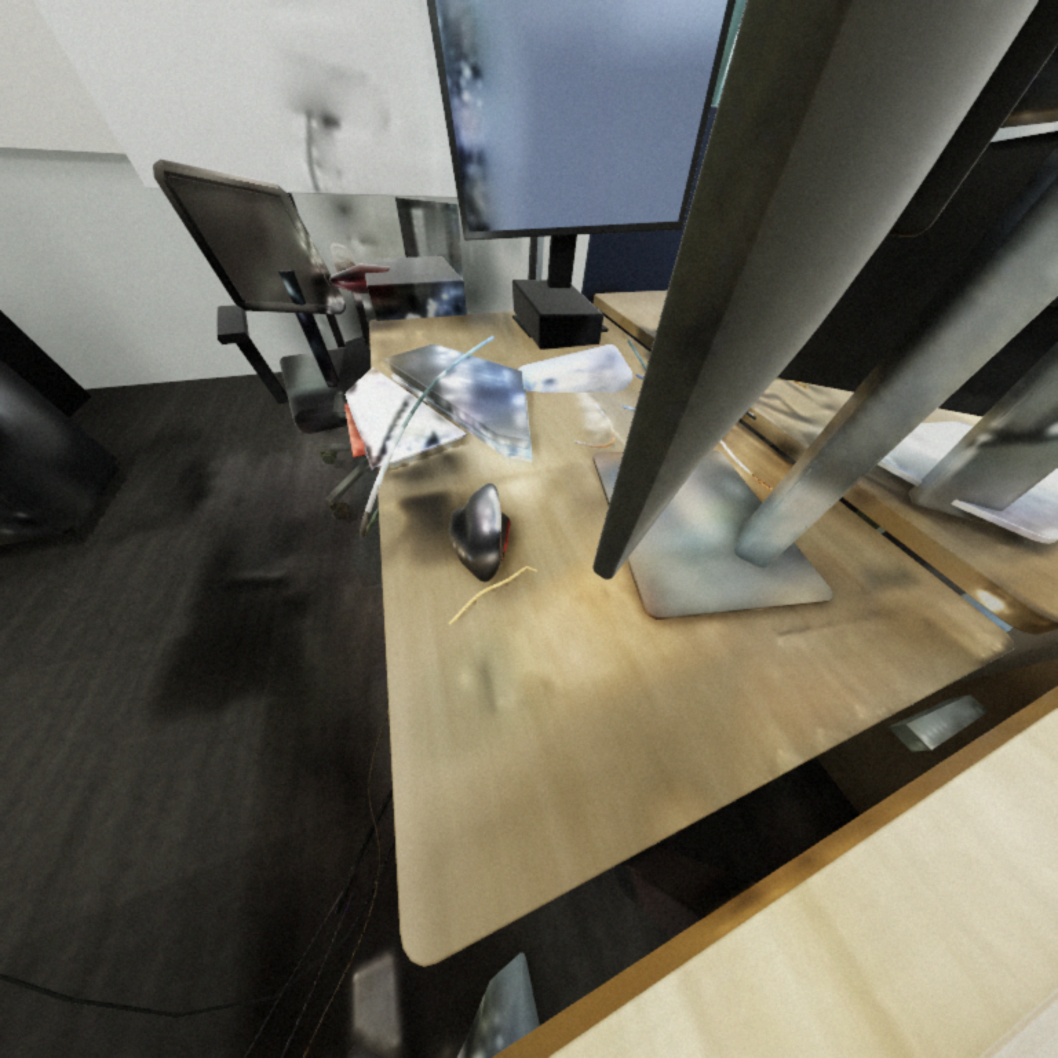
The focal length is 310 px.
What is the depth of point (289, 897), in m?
0.651
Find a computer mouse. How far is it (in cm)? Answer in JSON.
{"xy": [473, 548], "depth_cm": 31.5}
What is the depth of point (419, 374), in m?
0.538
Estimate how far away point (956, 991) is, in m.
0.094
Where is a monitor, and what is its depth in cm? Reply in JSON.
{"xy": [823, 154], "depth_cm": 6.0}
